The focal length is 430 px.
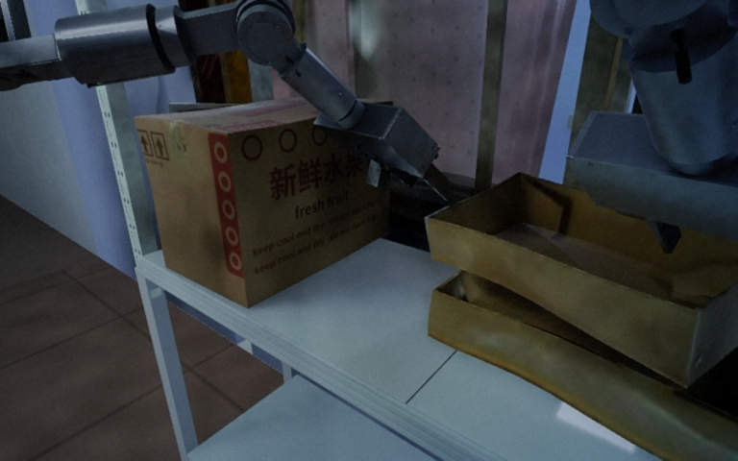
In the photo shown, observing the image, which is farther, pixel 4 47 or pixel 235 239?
pixel 235 239

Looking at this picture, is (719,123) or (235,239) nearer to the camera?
(719,123)

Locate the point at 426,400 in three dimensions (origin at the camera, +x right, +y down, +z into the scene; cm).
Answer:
(7.3, 21.6, 54.8)

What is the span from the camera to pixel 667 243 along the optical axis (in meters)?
0.408

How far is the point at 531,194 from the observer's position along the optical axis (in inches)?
30.33

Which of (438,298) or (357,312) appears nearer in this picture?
(438,298)

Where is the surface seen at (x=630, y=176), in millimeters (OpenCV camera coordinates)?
(187, -39, 307)

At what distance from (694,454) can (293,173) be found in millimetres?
646

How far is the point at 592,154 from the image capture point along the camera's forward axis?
1.053 ft

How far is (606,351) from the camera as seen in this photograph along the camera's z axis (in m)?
0.583

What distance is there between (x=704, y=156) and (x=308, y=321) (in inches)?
23.00

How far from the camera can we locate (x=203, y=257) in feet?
2.590

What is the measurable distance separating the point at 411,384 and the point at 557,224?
1.303 feet

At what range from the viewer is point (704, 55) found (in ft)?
0.633

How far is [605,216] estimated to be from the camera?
0.664m

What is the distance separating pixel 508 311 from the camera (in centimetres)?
69.0

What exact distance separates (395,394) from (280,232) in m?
0.349

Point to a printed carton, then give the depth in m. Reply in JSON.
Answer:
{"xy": [282, 191], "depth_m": 0.741}
